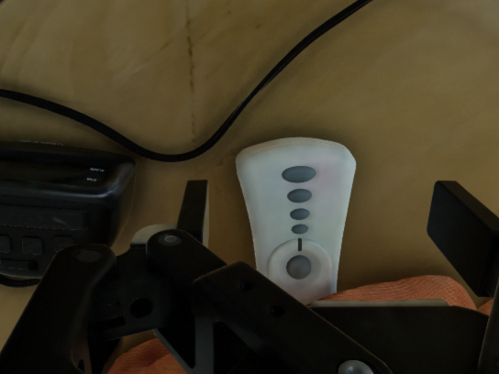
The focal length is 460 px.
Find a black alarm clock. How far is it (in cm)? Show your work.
Location: (71, 198)
Opposite edges: (18, 276), (28, 140)
Span in the image = √((28 - 18)² + (276 - 140)²) = 136 px
True span ≈ 7.0 cm
Distance = focal length · true span / span in the image = 460 · 7.0 / 136 = 23.7 cm
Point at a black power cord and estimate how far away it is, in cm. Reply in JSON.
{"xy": [215, 139], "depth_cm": 24.6}
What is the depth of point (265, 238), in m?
0.242
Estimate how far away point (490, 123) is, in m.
0.260
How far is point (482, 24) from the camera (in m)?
0.241
